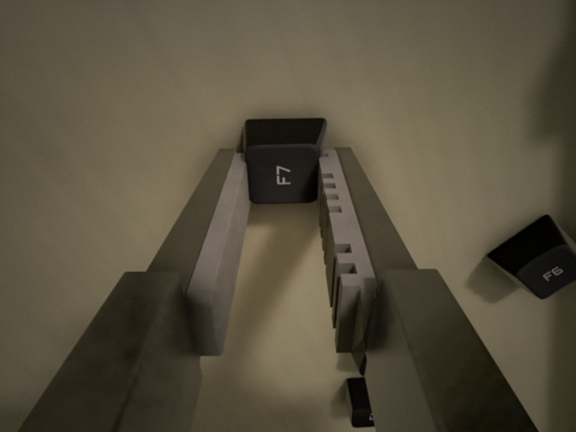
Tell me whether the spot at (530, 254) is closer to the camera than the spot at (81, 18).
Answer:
no
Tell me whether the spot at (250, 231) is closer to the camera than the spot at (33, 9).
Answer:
no
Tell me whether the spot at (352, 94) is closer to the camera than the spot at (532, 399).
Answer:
yes
